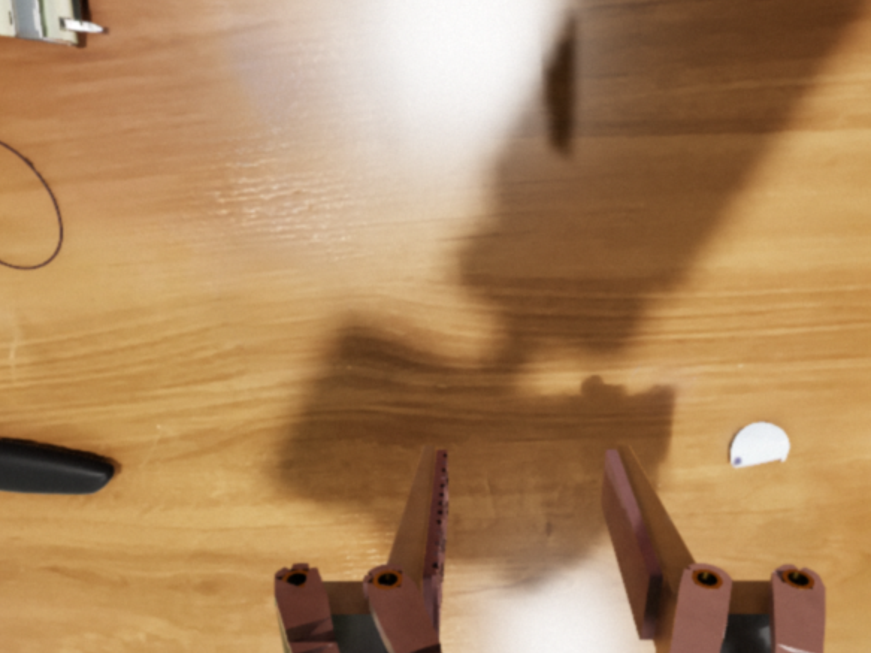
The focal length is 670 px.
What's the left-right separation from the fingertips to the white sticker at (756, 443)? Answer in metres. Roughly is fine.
Right by 0.10 m.

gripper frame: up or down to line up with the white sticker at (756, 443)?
Down.

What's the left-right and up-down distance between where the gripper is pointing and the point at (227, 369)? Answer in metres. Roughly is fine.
Left by 0.11 m and up by 0.00 m.

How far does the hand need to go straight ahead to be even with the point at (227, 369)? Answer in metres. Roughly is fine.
0.07 m.

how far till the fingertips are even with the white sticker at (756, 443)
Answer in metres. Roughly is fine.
0.07 m.

